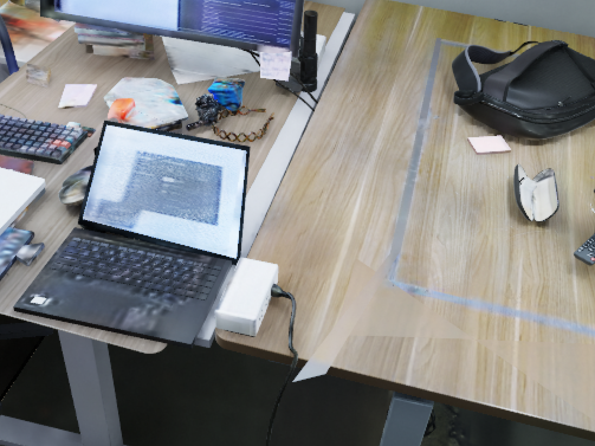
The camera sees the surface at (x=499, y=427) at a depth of 2.17 m.
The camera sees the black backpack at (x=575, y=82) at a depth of 1.89 m.
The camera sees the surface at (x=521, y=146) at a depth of 1.76 m.
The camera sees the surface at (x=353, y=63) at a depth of 2.01 m.
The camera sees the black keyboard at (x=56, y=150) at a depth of 1.69 m.
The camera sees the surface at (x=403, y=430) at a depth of 1.30 m.
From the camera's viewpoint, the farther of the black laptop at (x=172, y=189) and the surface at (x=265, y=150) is the surface at (x=265, y=150).
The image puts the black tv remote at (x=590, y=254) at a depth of 1.39 m.
